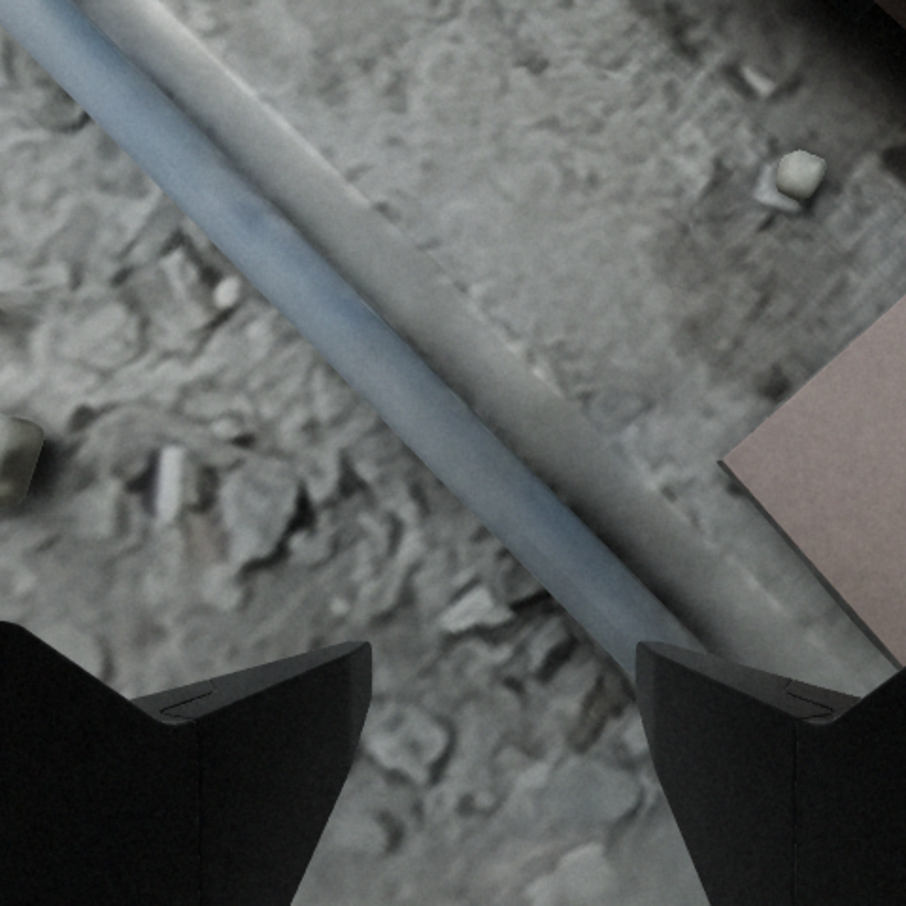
pre-approach fingertip alignment for the blue pipe @ x=140, y=133:
Left: 9.3 centimetres / up: 12.0 centimetres.
vertical error from the gripper's centerline to the spot at x=808, y=455, wrist view:
Up: 3.8 centimetres.
left-right and up-down from the gripper's centerline to the spot at x=754, y=4:
Right: 7.6 centimetres / up: 17.6 centimetres.
the spot at x=808, y=455 left-right relation to gripper:
Right.
axial distance tip to the blue pipe @ x=140, y=133:
4.7 centimetres.
fingertip plane to the spot at x=808, y=455:
5.3 centimetres.
